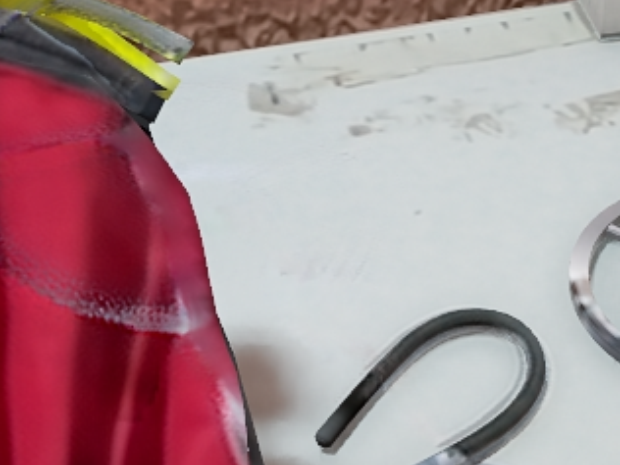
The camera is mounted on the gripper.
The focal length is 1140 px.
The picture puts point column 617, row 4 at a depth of 382 mm.
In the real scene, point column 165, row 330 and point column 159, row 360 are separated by 5 mm, point to point.
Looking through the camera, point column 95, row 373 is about 172 mm away.
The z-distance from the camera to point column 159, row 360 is 181 mm.
